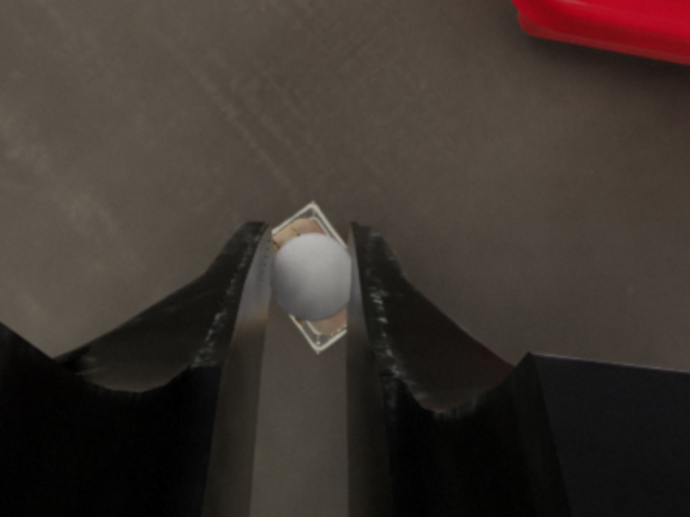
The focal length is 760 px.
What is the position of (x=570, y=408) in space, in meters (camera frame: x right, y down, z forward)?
(0.009, 0.006, 0.032)

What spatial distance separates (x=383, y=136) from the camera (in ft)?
0.716

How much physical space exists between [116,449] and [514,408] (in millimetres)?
28

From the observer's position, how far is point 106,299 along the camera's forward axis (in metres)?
0.213

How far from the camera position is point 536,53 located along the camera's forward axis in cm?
22.1

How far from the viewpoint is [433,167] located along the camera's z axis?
8.60 inches

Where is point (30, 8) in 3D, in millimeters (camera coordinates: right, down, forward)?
(-93, -74, 215)

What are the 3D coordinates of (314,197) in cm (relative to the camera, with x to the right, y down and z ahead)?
(-0.9, -1.8, 21.7)

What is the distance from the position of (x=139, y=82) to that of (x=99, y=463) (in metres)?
0.184

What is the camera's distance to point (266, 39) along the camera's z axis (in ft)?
0.714

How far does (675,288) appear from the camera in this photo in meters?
0.220

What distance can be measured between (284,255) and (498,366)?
0.193 feet

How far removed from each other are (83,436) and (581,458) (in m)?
0.028

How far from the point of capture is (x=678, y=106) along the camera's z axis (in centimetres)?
22.3

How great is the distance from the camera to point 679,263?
221 millimetres

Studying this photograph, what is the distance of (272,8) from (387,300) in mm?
144

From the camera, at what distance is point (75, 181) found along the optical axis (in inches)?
8.41

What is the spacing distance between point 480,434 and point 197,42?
0.636 ft
